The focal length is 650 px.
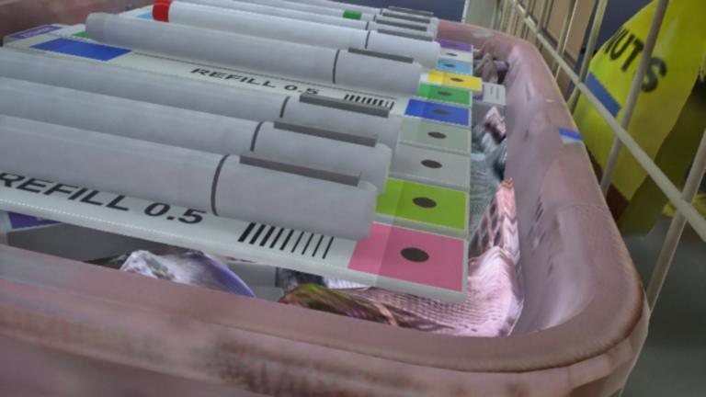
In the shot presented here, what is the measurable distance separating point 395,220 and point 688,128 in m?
0.135

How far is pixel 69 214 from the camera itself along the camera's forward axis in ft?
0.455

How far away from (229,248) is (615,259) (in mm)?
83

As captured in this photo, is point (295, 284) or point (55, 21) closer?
point (295, 284)

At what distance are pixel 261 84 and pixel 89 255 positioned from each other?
121 millimetres

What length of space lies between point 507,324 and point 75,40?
22.4cm

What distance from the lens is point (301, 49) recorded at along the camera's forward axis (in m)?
0.258

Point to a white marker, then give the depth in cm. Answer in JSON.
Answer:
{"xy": [63, 147], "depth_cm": 14.2}

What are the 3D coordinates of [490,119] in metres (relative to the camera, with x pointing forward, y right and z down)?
(0.239, 0.051, -0.029)

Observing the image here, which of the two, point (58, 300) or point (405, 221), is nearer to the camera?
point (58, 300)

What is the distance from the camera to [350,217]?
13.5cm

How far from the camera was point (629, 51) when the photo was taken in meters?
0.245

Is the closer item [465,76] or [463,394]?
[463,394]

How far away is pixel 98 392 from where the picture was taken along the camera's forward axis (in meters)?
0.136

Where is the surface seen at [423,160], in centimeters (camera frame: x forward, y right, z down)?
(19.7, 2.1, -1.2)

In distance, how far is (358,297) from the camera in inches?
5.11

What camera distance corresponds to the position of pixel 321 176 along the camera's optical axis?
13.8 cm

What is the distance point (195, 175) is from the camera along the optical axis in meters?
0.139
